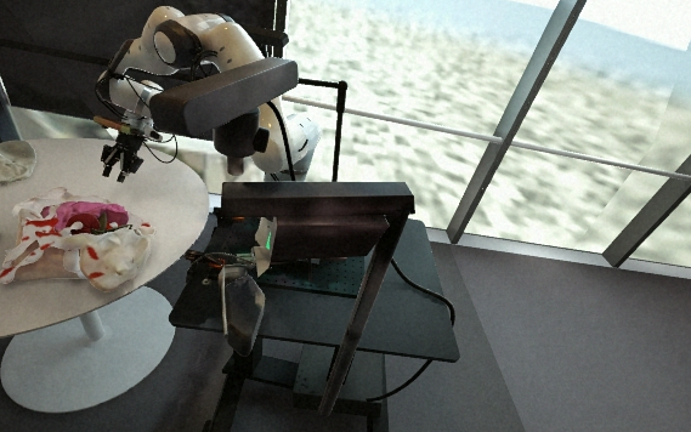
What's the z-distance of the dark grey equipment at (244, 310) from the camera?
78 cm.
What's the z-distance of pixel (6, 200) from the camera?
110 cm.
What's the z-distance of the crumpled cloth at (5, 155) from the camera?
122 cm.
